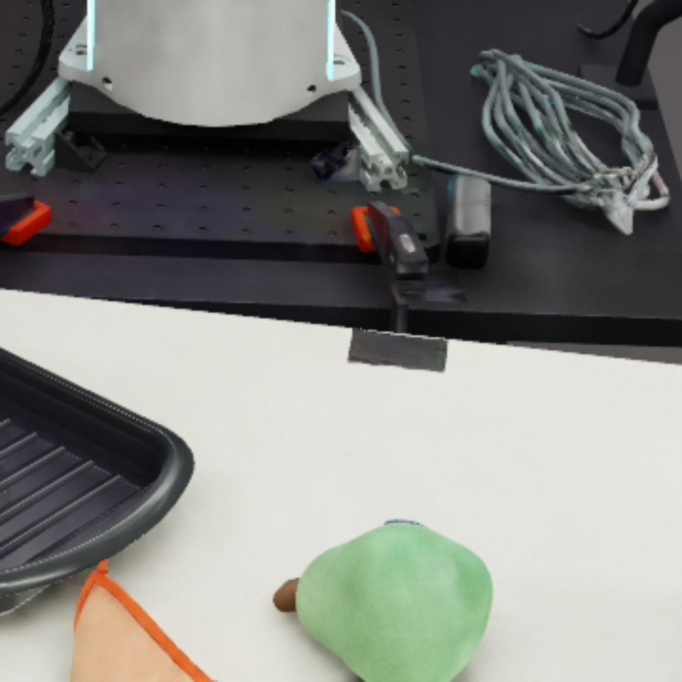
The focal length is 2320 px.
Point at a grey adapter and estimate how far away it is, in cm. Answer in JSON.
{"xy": [472, 247], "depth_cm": 134.3}
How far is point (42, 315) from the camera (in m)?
1.194
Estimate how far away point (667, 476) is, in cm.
110.7
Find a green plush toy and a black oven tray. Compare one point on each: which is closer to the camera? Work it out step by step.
Green plush toy: at (396, 592), depth: about 93.1 cm
Black oven tray: at (65, 472), depth: about 107.1 cm
Depths: 93.1 < 107.1
Closer: green plush toy
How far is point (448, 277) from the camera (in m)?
1.346
